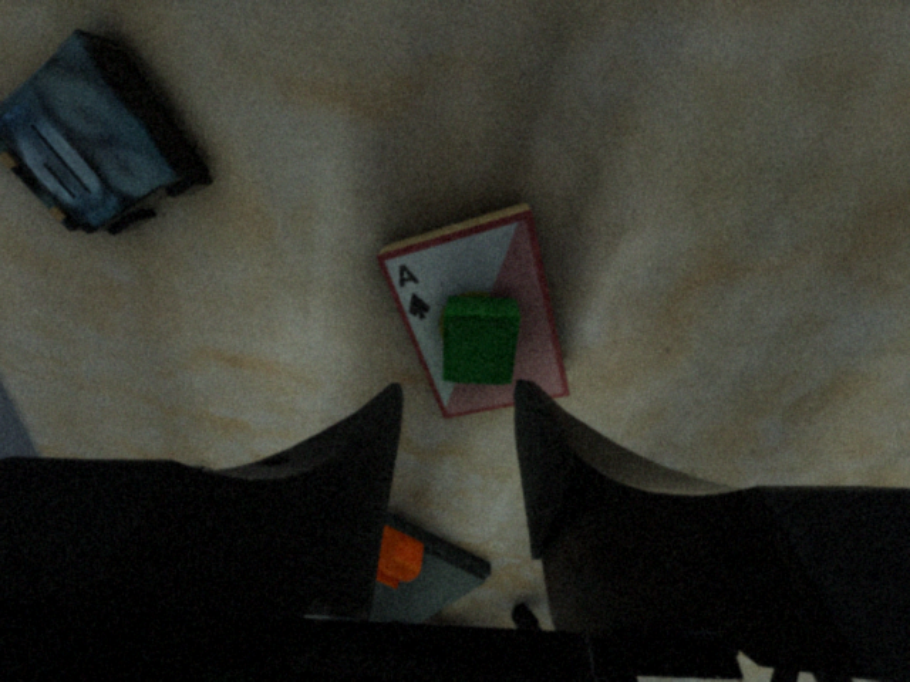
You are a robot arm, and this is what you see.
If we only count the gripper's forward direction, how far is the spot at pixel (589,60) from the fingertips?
8.5 centimeters ahead.
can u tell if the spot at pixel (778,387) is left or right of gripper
I'm going with right.
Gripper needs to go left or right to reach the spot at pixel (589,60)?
right
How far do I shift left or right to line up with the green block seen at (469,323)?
0.2 centimeters right, roughly.
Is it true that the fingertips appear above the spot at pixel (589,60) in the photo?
No.
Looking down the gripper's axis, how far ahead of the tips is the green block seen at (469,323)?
1.5 centimeters more.
